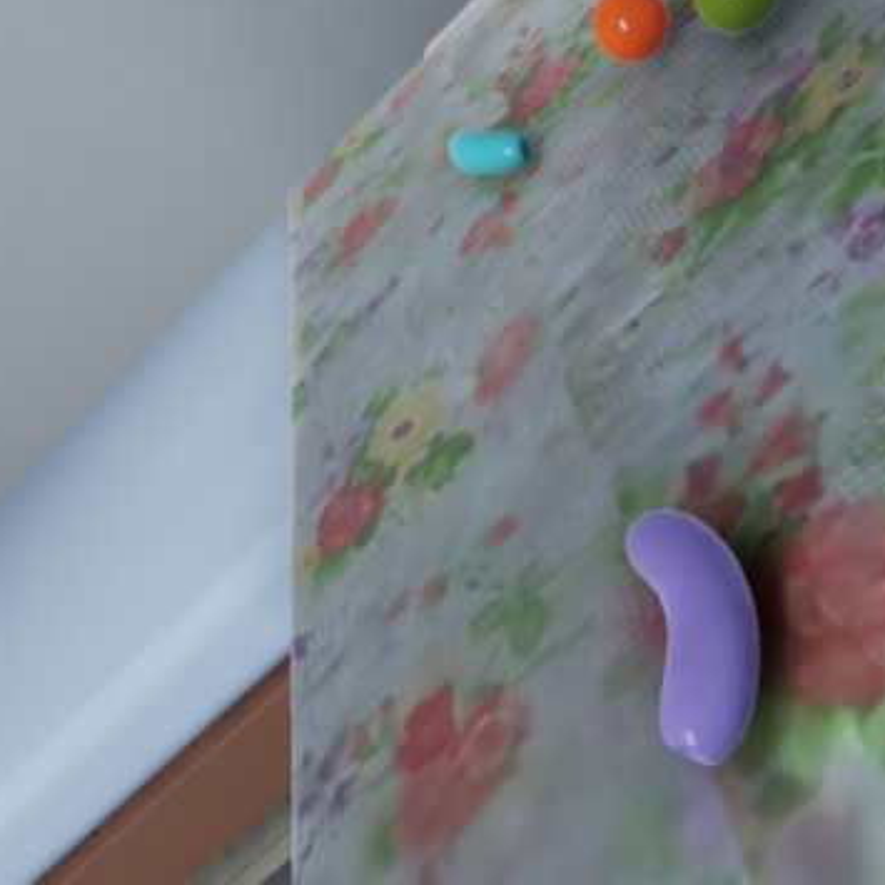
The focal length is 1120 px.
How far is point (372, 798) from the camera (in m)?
0.302
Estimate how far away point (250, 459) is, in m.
1.516
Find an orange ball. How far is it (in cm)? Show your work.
Location: (639, 23)
Opposite edges: (593, 24), (670, 24)
Span in pixels = 670 - 593 = 77 px
True span: about 3.3 cm
Distance from the camera = focal length * true span / span in pixels = 1120 * 3.3 / 77 = 48.0 cm
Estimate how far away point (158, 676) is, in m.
1.357
